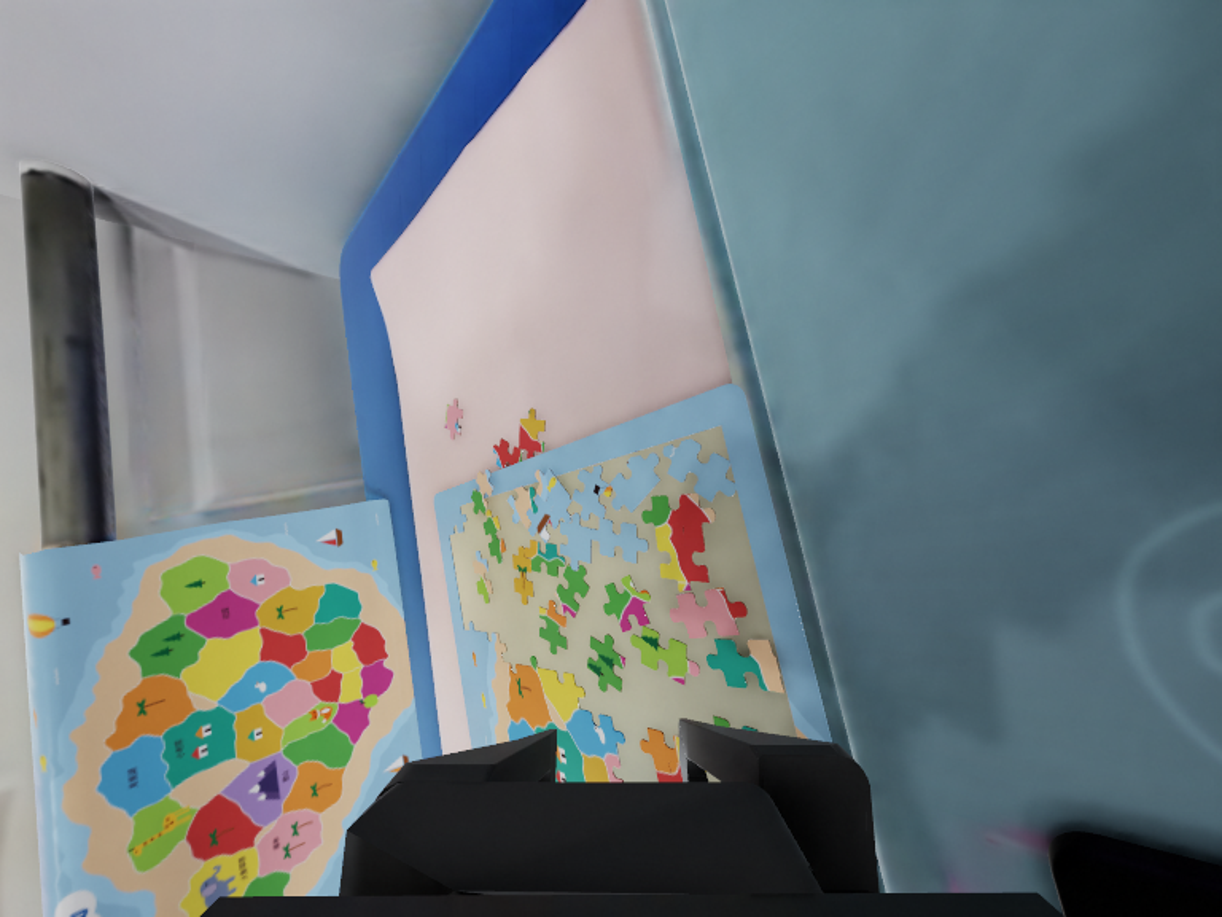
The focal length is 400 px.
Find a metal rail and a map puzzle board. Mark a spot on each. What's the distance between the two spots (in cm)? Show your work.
Metal rail: pixel (85, 472), depth ≈ 33.7 cm
Map puzzle board: pixel (747, 546), depth ≈ 17.4 cm
Offset across the image ≈ 50.5 cm
Depth offset = 33.7 - 17.4 = 16.3 cm
Straight-line distance = √(offset across the image² + depth offset²) = √(50.5² + 16.3²) = 53.1 cm
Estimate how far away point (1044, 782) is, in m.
0.109
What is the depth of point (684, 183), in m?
0.188
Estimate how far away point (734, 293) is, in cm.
17.2
